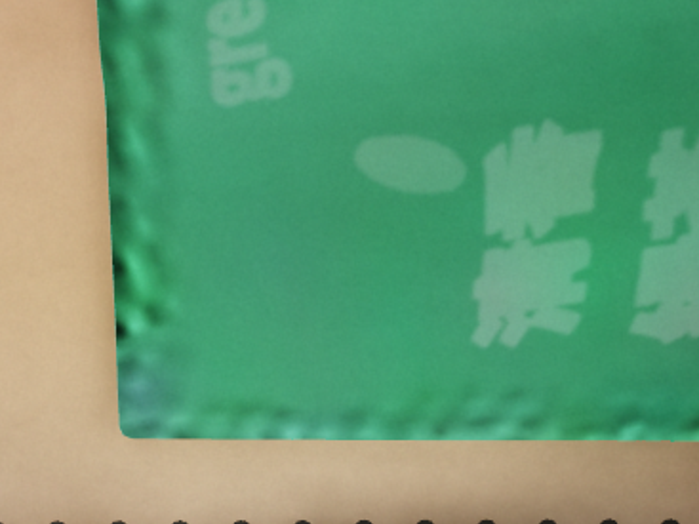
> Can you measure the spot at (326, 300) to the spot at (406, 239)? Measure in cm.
1.3cm
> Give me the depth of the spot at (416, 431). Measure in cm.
16.5cm
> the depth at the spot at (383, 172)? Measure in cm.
14.8cm
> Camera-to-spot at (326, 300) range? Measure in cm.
15.7cm
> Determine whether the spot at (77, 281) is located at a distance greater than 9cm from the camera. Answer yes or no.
yes
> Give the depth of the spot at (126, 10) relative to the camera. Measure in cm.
14.4cm
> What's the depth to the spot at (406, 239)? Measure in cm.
15.3cm
